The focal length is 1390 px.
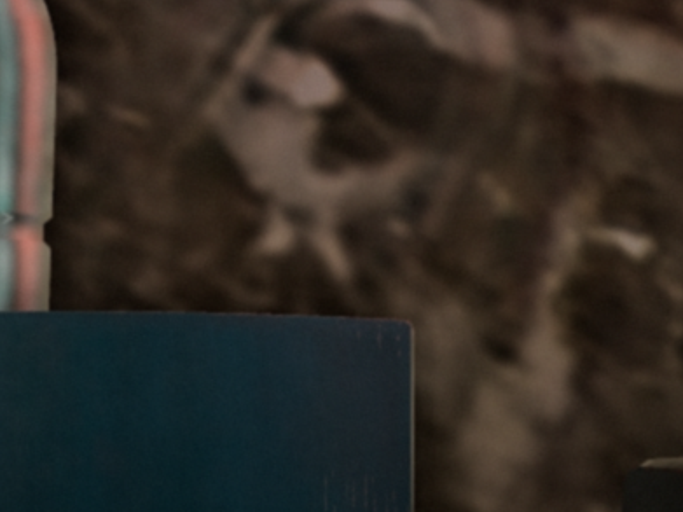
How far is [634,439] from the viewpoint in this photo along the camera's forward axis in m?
0.12

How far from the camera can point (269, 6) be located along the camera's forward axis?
0.397ft

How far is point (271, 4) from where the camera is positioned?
4.77 inches

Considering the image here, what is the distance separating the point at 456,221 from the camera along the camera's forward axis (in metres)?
0.12

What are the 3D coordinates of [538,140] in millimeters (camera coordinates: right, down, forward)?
(17, -10, 121)

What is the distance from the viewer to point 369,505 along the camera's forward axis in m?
0.10

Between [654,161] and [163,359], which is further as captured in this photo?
[654,161]

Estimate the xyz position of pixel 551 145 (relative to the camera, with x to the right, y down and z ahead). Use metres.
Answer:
(0.018, -0.009, 0.121)

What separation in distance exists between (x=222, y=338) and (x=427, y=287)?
23 mm

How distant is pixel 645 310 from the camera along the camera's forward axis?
12.0 cm

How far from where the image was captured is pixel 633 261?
12.0cm

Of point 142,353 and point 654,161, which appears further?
point 654,161

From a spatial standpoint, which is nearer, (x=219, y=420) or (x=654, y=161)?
(x=219, y=420)

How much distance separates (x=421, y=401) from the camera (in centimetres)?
11.7

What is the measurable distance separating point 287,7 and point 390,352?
0.03 metres

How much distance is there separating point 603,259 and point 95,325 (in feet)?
0.15

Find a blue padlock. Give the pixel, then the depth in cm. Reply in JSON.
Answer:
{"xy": [196, 458], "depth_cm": 10.1}

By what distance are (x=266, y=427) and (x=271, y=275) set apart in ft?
0.06
